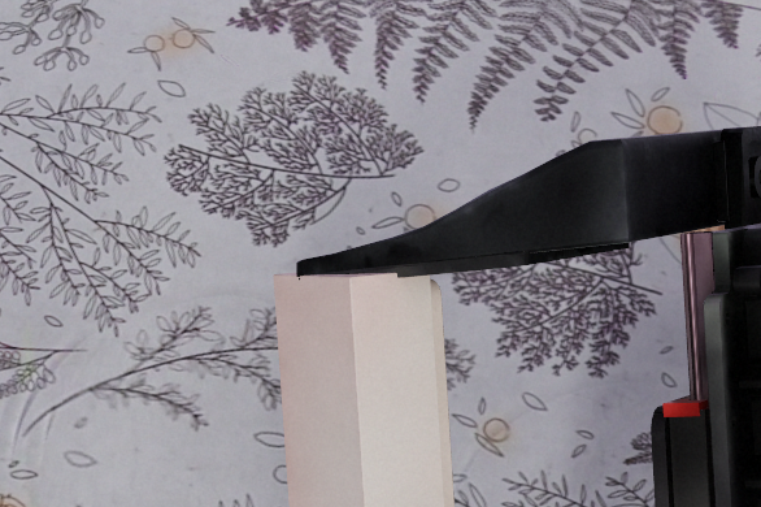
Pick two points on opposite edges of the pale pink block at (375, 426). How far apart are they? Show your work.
Real size ≈ 3.7 cm
Endpoints: (284, 433), (449, 422)
Size in the image = sqrt((449 - 284)^2 + (433 - 422)^2) = 165 px
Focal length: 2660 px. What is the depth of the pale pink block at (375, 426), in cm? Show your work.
Depth = focal length * real size / size in the image = 2660 * 3.7 / 165 = 59.6 cm
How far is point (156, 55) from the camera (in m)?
0.82
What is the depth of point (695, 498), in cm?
52.8
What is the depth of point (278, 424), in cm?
77.3
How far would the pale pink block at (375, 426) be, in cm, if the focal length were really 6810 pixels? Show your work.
Depth = focal length * real size / size in the image = 6810 * 3.7 / 165 = 152.7 cm
